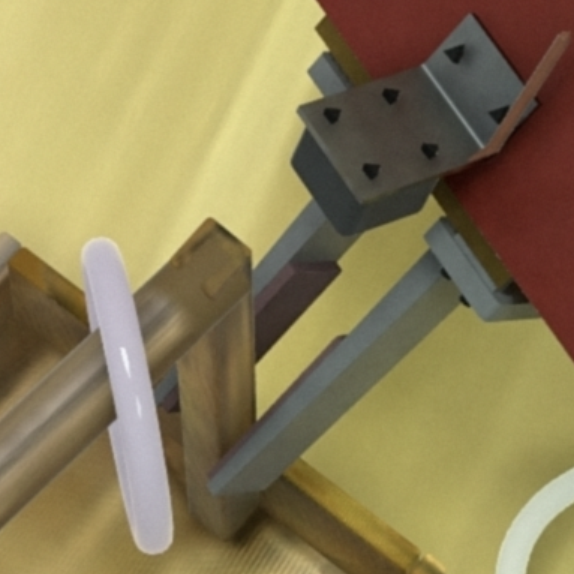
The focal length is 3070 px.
(1) How far apart, point to point, are point (x=276, y=295) and the lilac bracelet near (x=131, y=457) in centimetres? Answer in a sentence.
Solution: The lilac bracelet near (x=131, y=457) lies at a distance from point (x=276, y=295) of about 8.7 cm.
(2) How far apart, point to point, are point (x=445, y=177) and point (x=26, y=559) in centimetres? Answer in a sentence.
Solution: Point (x=26, y=559) lies at a distance from point (x=445, y=177) of about 18.0 cm.
(3) How far apart, point to point, are point (x=116, y=249) and point (x=349, y=204) in centimetres? Answer in a sentence.
Solution: Point (x=349, y=204) lies at a distance from point (x=116, y=249) of about 5.4 cm.
(4) How far apart, point to point, are point (x=212, y=324) and point (x=501, y=231) in centimetres? Answer in a sentence.
Solution: Point (x=501, y=231) lies at a distance from point (x=212, y=324) of about 6.7 cm.
(5) From the camera, how far is the lilac bracelet near (x=131, y=457) in centimetres? Answer in a sentence.
Solution: The scene depth at the lilac bracelet near (x=131, y=457) is 65.8 cm.
(6) How far is point (x=349, y=204) from me, looking through this camera in centimetres? Tell me briefly.
Solution: Measured from the camera, point (x=349, y=204) is 66.3 cm away.
(7) Need the closer of point (x=212, y=324) and point (x=26, y=559) to the camera. Answer in a sentence.
Solution: Weighing point (x=212, y=324) against point (x=26, y=559) for camera distance, the nearer is point (x=212, y=324).
(8) Where along the depth axis is point (x=116, y=249), counting from the camera in centimetres? Tell me briefly.
Solution: The scene depth at point (x=116, y=249) is 67.8 cm.
